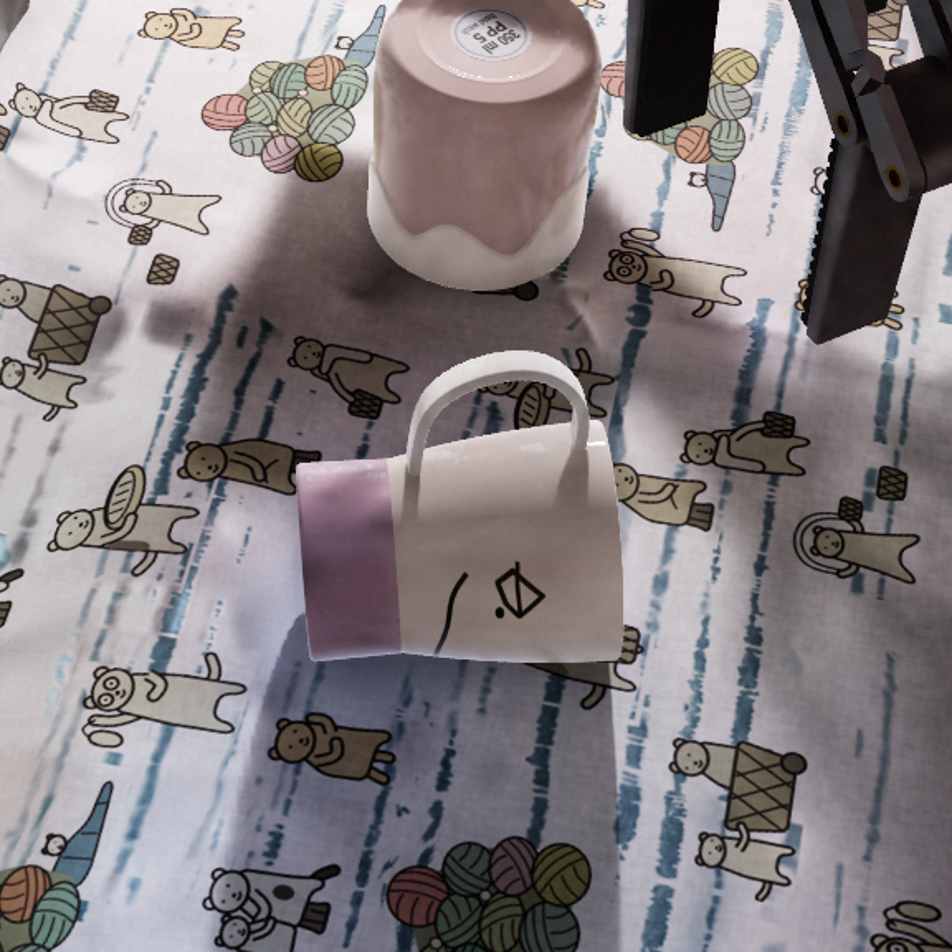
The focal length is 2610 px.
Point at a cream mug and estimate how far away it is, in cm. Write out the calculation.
Location: (442, 569)
Endpoints: (299, 518), (618, 502)
Apparent span = √((618 - 299)² + (518 - 502)²) = 319 px
Physical span ≈ 10.2 cm
Depth = focal length × physical span / apparent span = 2610 × 10.2 / 319 = 83.5 cm
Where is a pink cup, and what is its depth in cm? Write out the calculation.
Location: (456, 90)
Endpoints: (373, 137), (589, 148)
Apparent span = √((589 - 373)² + (148 - 137)²) = 216 px
Physical span ≈ 8.0 cm
Depth = focal length × physical span / apparent span = 2610 × 8.0 / 216 = 96.7 cm
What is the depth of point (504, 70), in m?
0.940
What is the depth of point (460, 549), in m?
0.833
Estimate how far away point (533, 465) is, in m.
0.841
